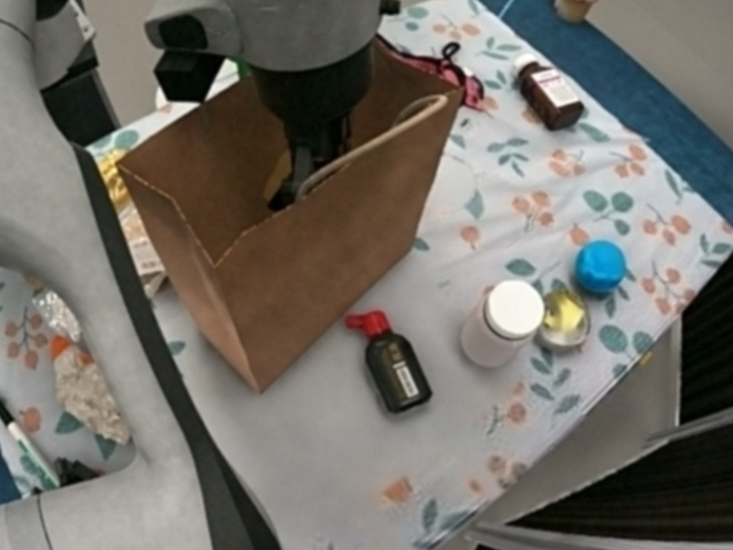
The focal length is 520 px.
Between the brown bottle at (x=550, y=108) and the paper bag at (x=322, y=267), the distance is 41.1 centimeters.
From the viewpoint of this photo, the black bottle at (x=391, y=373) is 48.0 centimeters away.
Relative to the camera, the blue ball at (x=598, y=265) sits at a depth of 50.9 centimeters.
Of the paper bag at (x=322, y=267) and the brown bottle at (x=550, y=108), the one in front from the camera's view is the paper bag.
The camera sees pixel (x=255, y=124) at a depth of 37.3 centimeters.
